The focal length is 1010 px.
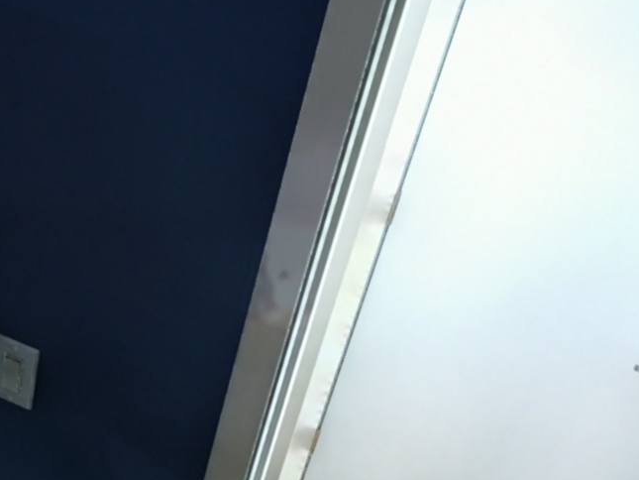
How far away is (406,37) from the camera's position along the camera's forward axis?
7.351ft

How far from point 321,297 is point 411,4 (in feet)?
2.55

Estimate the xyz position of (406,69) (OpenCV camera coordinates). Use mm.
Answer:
(193, -377, 2272)

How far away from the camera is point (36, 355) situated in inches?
56.92

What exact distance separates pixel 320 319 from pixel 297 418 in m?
0.33

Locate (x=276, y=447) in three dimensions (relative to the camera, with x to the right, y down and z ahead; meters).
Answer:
(-0.120, 0.589, 2.838)

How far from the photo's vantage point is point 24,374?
1.47 m

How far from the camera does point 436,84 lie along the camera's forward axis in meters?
2.27

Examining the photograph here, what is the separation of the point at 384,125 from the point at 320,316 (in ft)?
1.82

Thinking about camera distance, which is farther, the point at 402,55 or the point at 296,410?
the point at 296,410

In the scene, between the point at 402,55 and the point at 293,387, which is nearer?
the point at 402,55

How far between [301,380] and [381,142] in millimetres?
727

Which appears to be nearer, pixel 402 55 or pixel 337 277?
pixel 402 55

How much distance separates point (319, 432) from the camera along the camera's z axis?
9.056 feet

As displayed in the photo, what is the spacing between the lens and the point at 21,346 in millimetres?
1447

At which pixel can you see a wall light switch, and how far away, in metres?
(26, 395), 1.484 metres

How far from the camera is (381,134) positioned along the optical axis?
7.716ft

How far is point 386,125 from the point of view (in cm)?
234.0
